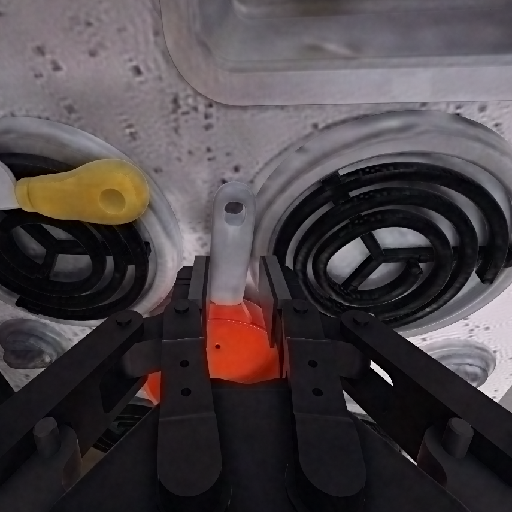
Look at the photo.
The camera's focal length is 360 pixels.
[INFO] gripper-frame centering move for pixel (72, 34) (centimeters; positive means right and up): [-6, 10]
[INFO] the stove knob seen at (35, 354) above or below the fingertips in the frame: below
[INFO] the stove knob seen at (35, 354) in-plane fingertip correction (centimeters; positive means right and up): [-14, -9]
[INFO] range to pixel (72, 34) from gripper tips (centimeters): 12
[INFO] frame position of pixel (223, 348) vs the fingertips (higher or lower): lower
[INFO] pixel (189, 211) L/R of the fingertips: left
